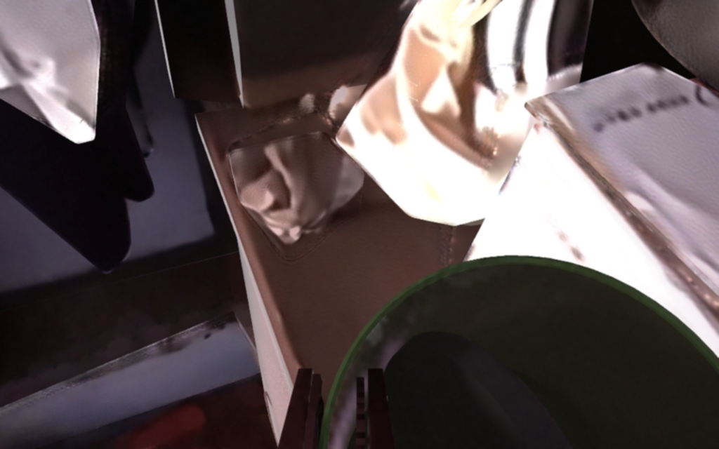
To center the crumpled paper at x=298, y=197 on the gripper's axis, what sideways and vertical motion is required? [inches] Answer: left: 1.3 in, then down: 0.5 in
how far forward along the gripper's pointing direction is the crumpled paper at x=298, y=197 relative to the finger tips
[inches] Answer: 8.3 in
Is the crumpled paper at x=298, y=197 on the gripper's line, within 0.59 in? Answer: no
